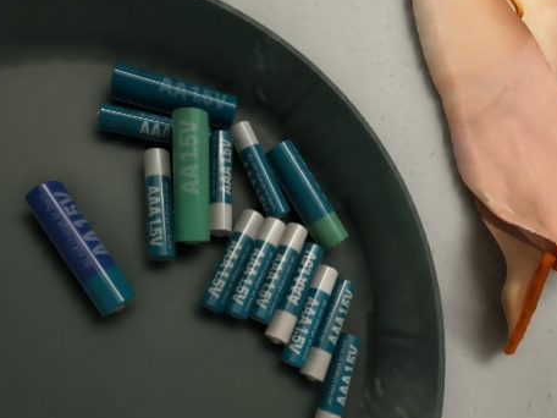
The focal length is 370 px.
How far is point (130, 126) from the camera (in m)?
0.146
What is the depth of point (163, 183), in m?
0.144
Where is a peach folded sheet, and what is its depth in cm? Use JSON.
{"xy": [555, 170], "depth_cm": 22.6}
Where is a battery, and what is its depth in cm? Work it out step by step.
Pixel: (285, 317)
Edge pixels: (274, 342), (317, 244)
Span in the image = sqrt((317 - 274)^2 + (342 - 244)^2) = 107 px
Physical span: about 4.5 cm
Distance from the camera = focal length * physical span / span in the image = 370 * 4.5 / 107 = 15.6 cm
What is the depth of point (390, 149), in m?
0.200
